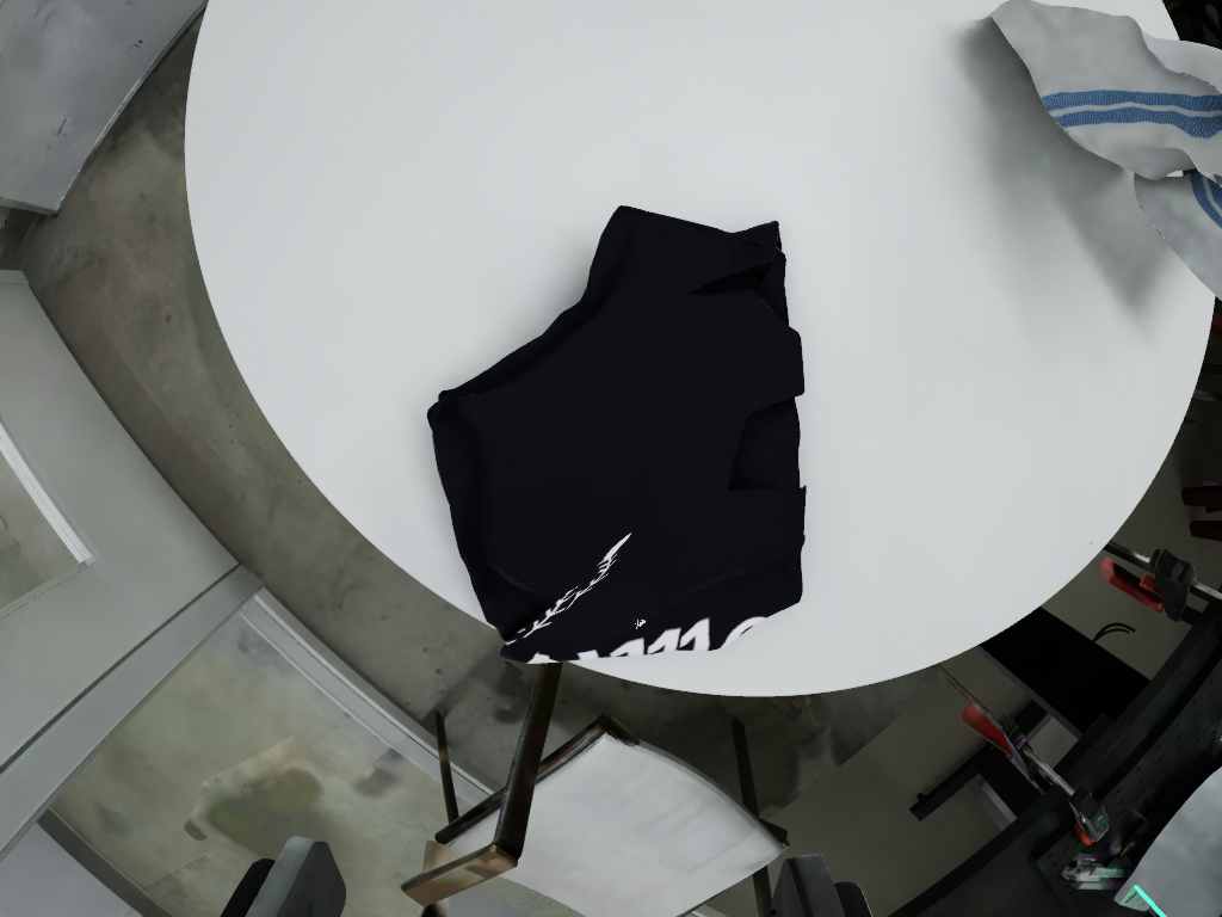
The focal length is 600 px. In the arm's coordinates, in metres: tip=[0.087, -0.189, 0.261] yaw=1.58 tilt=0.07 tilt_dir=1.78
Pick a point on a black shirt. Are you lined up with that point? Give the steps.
Black shirt: pixel (674, 402)
Spot straight below the gripper: (562, 533)
Offset right in the image ≈ 0.054 m
Offset up in the image ≈ 0.062 m
Image right, in the arm's axes = (cos(yaw), sin(yaw)) = (cos(1.58), sin(1.58)) = (-0.009, 1.000)
Image up, in the arm's axes = (-sin(yaw), cos(yaw)) = (-1.000, -0.009)
Move = offset right × image right + offset up × image up = 0.054 × (-0.009, 1.000) + 0.062 × (-1.000, -0.009) = (-0.062, 0.053) m
New position = tip + move = (0.087, -0.189) + (-0.062, 0.053) = (0.025, -0.136) m
Length of the move = √((-0.062)² + 0.053²) = 0.082 m
Lined up (within 0.02 m)? 0.082 ≥ 0.02, so no
